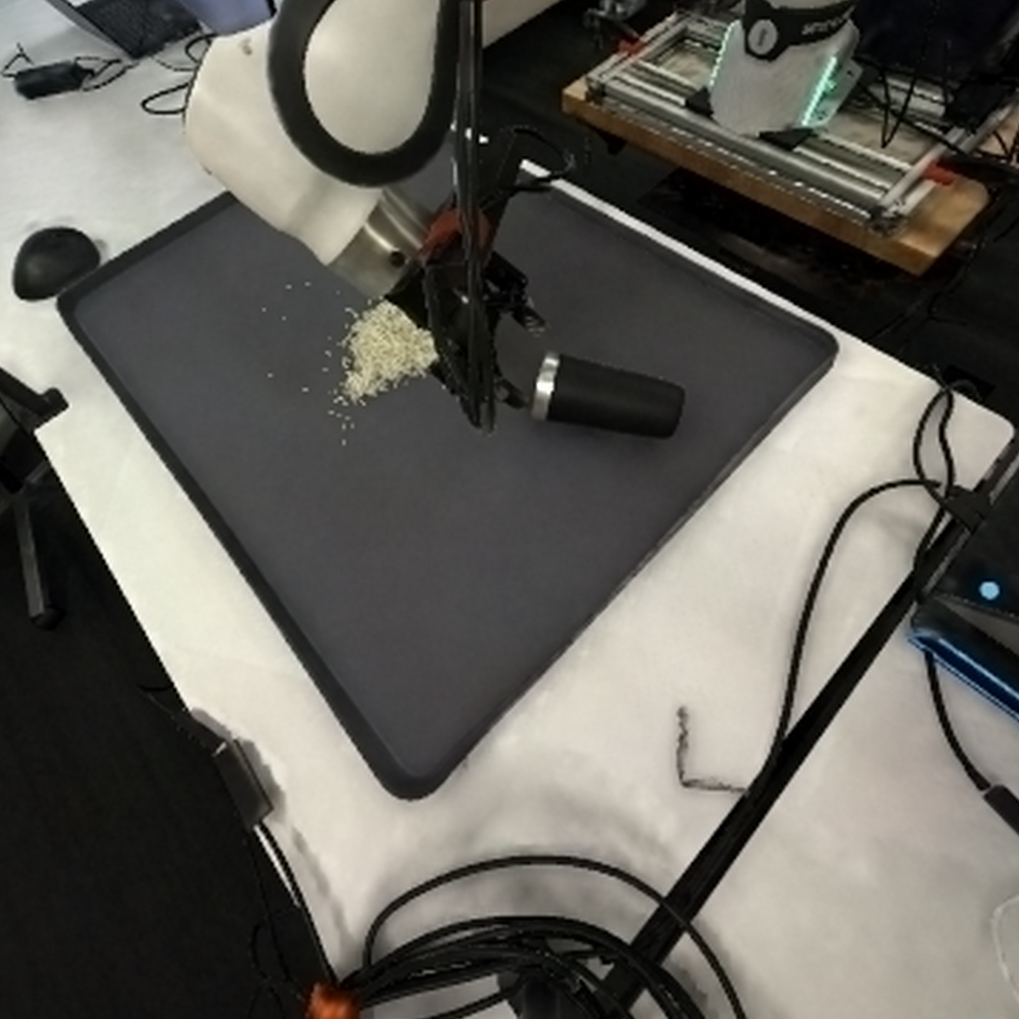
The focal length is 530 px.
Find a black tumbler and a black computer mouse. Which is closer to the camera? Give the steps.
Black tumbler: at (617, 392), depth: about 51.7 cm
Black computer mouse: at (44, 261), depth: about 75.0 cm
Compare the depths: 51.7 < 75.0
Closer: black tumbler
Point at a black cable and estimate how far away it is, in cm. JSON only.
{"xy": [366, 977], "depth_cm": 37.0}
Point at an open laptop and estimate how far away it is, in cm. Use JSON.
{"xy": [101, 12], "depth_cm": 119.5}
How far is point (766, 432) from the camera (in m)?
0.53
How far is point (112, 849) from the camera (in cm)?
108.5
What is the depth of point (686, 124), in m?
0.78
